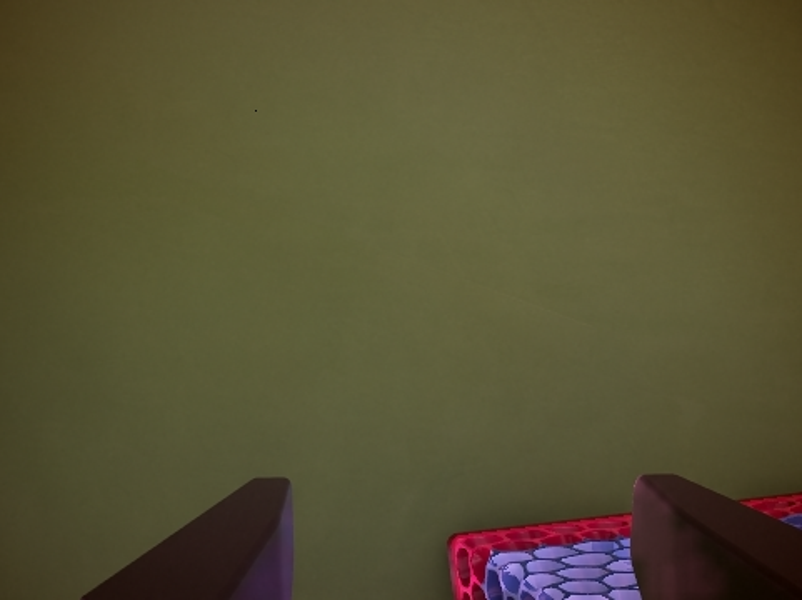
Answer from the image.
Query: Figure out the distance from the fingertips to point (702, 479). Answer in cm.
Result: 26.2 cm
Query: How far do the fingertips need to slide left or right to match up with point (305, 557)? Answer in cm.
Result: 3.0 cm to the left
Query: Identify whether the end effector should move up or down in the wrist image to point at point (305, 557).
Result: down
Query: Is the fingertip distance to point (571, 169) shorter than 70 cm? Write 1 for yes and 0 for no.
Result: 1
Query: What's the remaining forward stroke to point (305, 557)? Answer in cm.
Result: 19.6 cm
